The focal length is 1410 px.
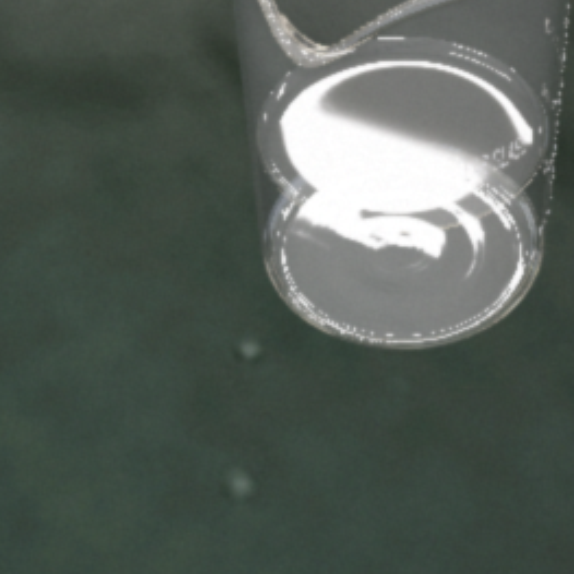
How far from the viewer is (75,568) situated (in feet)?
0.91

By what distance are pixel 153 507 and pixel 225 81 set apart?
132mm

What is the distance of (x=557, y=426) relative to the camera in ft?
0.96

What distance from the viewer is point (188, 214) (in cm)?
34.0

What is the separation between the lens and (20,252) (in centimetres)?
33.6

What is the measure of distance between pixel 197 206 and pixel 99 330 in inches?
1.70

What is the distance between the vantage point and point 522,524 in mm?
278

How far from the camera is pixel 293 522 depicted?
0.28 m

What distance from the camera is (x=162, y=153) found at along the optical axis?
13.98 inches

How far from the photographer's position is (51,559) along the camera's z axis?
0.28m

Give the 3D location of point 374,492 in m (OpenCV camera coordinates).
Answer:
(0.017, 0.041, 0.285)

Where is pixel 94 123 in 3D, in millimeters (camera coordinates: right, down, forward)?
(-50, -43, 365)

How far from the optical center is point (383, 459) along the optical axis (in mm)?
290

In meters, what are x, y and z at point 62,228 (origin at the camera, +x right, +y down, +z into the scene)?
(-0.054, -0.014, 0.340)
